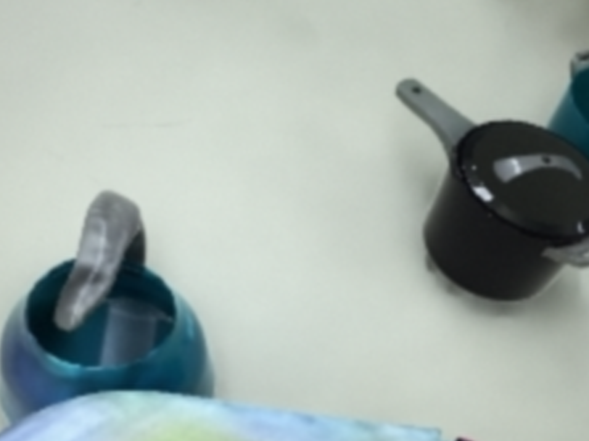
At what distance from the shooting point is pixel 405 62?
684mm

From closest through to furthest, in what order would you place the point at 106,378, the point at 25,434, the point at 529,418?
1. the point at 25,434
2. the point at 106,378
3. the point at 529,418

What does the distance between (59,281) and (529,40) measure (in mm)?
565

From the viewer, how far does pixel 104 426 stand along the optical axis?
18.3 cm

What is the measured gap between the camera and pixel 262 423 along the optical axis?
19.0 cm

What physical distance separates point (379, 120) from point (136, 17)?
0.776 ft

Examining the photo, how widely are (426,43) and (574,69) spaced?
0.173 metres

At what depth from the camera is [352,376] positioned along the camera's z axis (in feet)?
1.454

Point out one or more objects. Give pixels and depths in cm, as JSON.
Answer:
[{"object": "black pot lid", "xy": [571, 207], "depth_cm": 45.3}]

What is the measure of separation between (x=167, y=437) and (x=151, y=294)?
264 mm

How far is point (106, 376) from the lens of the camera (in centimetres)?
33.6

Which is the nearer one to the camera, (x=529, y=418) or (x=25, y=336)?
(x=25, y=336)

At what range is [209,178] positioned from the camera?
53.7 centimetres

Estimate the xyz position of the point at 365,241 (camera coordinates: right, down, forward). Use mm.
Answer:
(54, 17, 523)

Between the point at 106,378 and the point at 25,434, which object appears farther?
the point at 106,378

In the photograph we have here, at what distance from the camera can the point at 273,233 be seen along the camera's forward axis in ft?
1.679

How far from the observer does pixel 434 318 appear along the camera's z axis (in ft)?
1.596

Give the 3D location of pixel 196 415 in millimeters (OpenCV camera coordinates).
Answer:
(-27, 55, 189)
